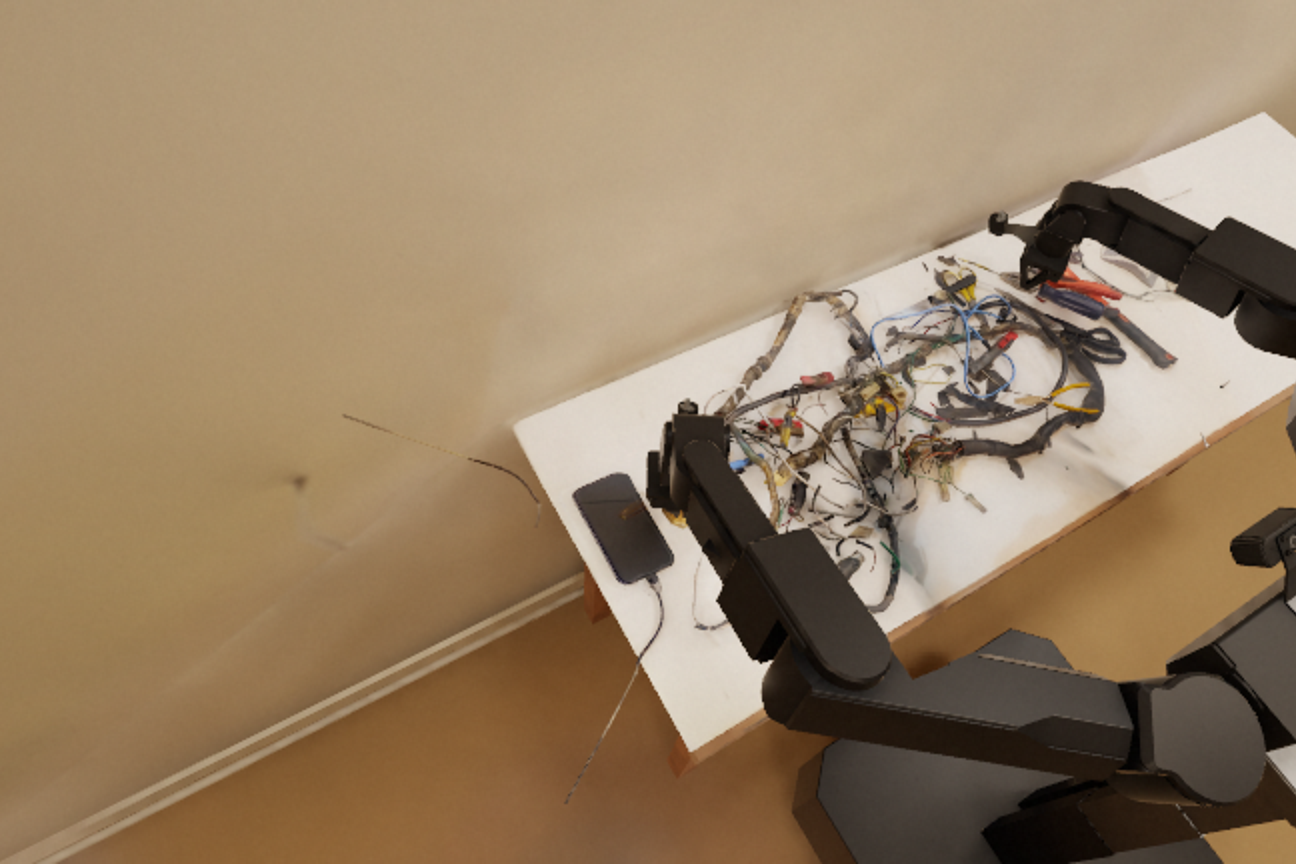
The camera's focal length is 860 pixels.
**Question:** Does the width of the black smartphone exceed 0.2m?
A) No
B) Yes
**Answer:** A)

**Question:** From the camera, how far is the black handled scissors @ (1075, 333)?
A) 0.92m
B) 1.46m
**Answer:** B)

